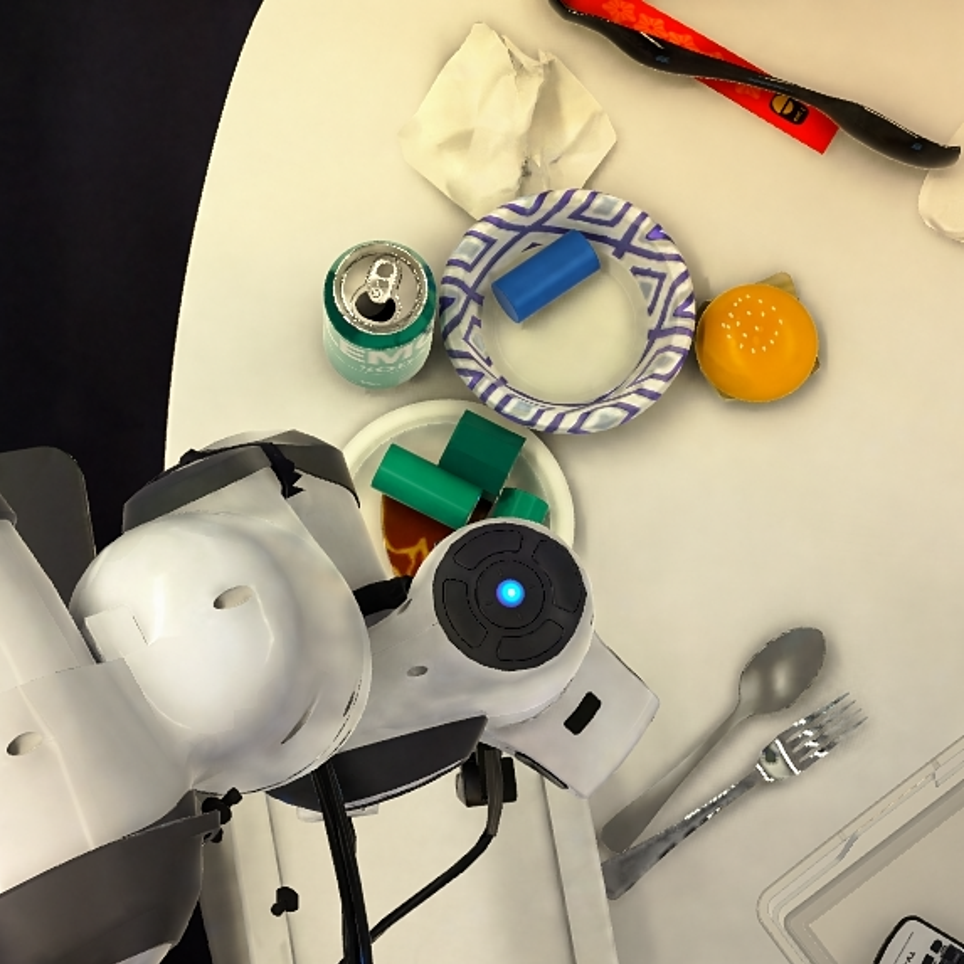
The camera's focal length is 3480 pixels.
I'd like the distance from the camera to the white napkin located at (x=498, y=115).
Looking through the camera, the white napkin located at (x=498, y=115) is about 6.9 feet away.
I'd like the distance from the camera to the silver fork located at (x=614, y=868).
Looking through the camera, the silver fork located at (x=614, y=868) is about 6.7 feet away.
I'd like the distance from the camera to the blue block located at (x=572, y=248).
Looking through the camera, the blue block located at (x=572, y=248) is about 6.8 feet away.
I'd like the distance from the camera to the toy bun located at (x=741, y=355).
Looking through the camera, the toy bun located at (x=741, y=355) is about 6.8 feet away.
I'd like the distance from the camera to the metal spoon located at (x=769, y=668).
Looking through the camera, the metal spoon located at (x=769, y=668) is about 6.8 feet away.
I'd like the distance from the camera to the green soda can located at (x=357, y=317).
Looking through the camera, the green soda can located at (x=357, y=317) is about 6.5 feet away.
